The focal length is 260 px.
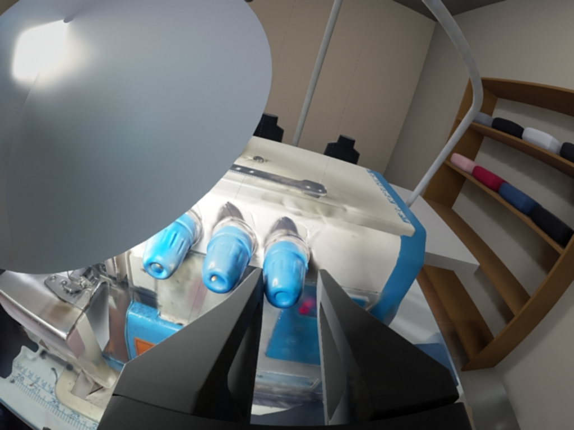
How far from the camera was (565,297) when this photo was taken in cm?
80.0

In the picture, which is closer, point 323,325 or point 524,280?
point 323,325

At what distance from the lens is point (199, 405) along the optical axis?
0.036 m

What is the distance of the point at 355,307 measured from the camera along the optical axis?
2.85 inches

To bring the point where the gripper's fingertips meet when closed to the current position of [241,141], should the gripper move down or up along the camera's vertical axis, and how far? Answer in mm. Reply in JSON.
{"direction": "up", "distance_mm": 39}

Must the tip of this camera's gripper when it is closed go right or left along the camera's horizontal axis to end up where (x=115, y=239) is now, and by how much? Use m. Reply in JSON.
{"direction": "left", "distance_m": 0.021}

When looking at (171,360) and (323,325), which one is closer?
(171,360)

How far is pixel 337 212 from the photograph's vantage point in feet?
0.472

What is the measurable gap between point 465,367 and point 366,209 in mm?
1646

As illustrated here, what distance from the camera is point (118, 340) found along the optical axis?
16.8 centimetres

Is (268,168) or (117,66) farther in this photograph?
(268,168)

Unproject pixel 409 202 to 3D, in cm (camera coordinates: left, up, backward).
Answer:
(-11.8, 1.2, -23.1)

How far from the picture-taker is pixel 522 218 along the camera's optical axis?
100.7cm

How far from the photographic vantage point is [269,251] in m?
0.128

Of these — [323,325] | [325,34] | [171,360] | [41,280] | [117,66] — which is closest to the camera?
[117,66]

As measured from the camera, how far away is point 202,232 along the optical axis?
14.0 cm

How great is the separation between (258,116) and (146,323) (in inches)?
6.89

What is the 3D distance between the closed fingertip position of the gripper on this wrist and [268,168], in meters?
0.082

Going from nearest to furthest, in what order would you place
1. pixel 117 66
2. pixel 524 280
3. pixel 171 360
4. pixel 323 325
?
pixel 117 66 → pixel 171 360 → pixel 323 325 → pixel 524 280

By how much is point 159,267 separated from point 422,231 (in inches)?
6.01

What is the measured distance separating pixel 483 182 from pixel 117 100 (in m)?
1.946

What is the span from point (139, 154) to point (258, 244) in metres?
0.120

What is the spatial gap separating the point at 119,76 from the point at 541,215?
159.4 centimetres

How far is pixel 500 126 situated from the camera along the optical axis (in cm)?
125.8

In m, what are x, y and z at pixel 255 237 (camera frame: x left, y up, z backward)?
(0.017, -0.012, -0.139)

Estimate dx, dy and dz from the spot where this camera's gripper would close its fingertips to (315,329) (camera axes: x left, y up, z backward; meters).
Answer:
(-0.018, -0.049, -0.051)

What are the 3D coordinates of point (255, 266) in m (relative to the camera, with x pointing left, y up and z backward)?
(0.019, -0.031, -0.152)
